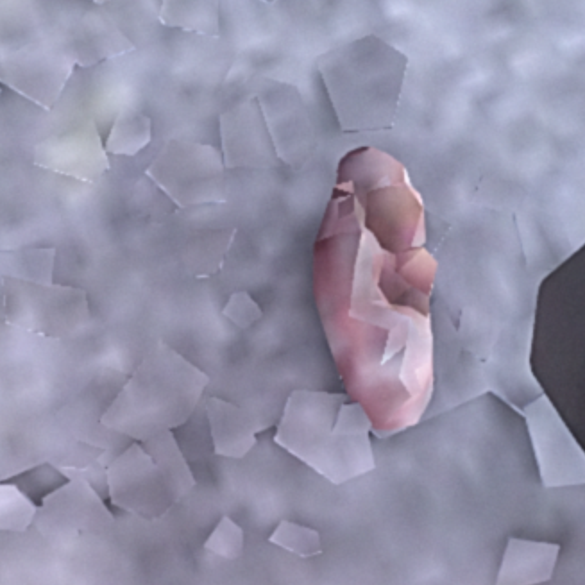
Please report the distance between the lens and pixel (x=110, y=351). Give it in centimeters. roughly 12.1 cm
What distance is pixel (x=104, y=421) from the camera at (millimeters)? roughly 117 mm
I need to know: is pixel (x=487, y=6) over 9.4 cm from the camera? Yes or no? yes
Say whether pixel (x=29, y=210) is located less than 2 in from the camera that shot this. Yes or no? no
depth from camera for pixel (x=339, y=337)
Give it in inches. roughly 4.8 in
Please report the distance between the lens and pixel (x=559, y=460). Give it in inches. roughly 5.0 in
